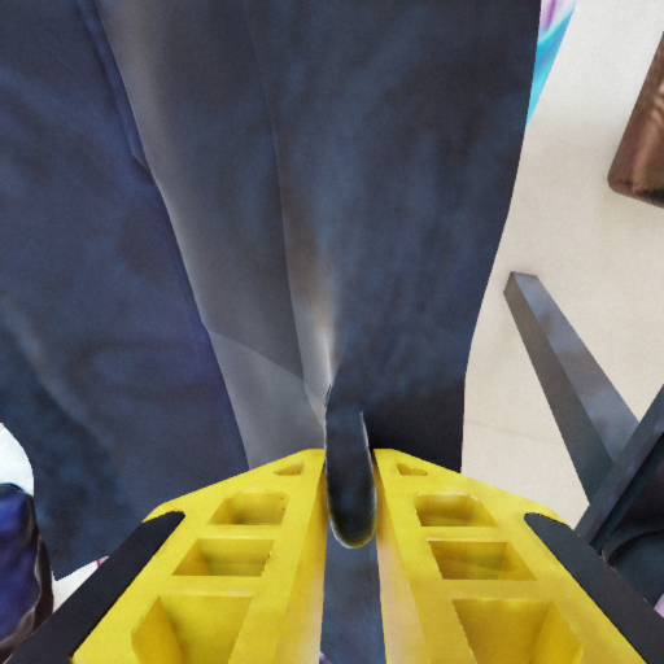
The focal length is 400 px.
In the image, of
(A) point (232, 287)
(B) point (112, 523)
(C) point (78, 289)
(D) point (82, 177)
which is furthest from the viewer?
(B) point (112, 523)

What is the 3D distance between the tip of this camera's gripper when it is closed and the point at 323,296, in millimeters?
49

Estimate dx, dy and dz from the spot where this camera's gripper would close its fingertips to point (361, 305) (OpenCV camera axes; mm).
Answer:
(3, -38, 1)

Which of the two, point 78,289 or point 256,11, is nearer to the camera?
point 256,11

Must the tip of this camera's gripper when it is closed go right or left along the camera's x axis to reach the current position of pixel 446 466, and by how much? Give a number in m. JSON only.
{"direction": "right", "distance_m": 0.024}

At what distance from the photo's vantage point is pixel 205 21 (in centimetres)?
13.6

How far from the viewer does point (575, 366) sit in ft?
1.321

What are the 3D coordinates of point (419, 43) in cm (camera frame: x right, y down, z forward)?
(2.1, -6.9, 9.5)

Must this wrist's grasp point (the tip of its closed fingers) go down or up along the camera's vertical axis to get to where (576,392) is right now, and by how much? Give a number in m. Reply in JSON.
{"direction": "down", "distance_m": 0.023}

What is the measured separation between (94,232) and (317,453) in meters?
0.230

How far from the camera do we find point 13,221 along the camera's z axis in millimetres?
250

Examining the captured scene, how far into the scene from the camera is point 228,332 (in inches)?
8.81

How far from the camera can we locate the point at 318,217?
0.405 feet

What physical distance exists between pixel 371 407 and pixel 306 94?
0.316 feet

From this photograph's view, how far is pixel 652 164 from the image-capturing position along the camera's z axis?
17.63 inches

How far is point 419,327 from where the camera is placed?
87 millimetres

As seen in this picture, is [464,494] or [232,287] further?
[232,287]

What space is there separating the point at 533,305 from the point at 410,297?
0.524 m

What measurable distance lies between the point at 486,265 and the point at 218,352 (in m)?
0.200

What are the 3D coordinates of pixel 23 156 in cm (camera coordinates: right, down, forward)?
(-18.0, -10.3, 23.3)

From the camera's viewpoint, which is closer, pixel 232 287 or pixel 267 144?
pixel 267 144

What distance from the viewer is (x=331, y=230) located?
11.6cm

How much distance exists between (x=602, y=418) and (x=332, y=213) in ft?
1.065

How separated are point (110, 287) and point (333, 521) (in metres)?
0.239

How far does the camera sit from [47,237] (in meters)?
0.250

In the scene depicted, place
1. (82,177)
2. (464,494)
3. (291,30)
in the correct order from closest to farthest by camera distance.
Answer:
(464,494)
(291,30)
(82,177)

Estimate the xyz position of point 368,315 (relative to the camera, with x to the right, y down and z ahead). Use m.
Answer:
(0.008, -0.004, 0.090)
